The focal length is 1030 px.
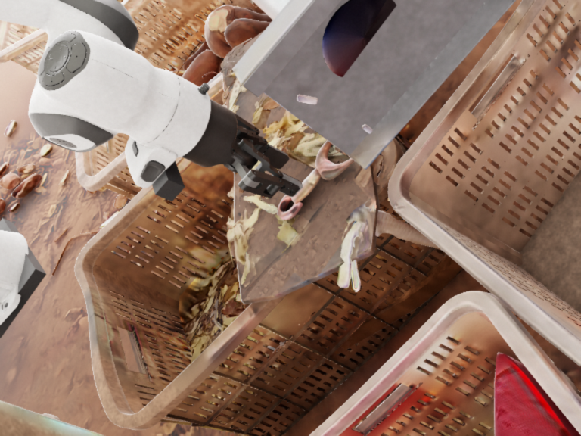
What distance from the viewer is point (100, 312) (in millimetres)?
1530

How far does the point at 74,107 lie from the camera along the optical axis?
1088 millimetres

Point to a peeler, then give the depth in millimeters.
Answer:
[321, 169], 1292 millimeters

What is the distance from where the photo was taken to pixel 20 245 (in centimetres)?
157.5

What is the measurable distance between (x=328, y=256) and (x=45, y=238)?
3.713ft

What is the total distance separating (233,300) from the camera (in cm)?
157.6

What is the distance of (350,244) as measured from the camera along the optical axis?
1.23 m

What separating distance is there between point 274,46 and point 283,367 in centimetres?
56.2

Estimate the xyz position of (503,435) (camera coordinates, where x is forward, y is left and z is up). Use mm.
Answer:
(1085, -224, -229)

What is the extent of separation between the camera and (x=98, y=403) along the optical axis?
6.161 feet

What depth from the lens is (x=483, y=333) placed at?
115.8cm

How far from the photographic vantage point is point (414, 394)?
1.17m

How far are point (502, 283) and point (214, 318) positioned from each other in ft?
2.00

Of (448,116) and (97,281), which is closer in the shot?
(448,116)

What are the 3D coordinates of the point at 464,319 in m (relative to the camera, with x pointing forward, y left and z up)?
(1.125, -0.190, -0.111)

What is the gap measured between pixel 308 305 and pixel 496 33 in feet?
1.81

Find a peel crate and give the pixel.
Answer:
(106, 350)

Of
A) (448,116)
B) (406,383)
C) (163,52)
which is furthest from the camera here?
(163,52)

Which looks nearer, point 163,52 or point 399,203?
point 399,203
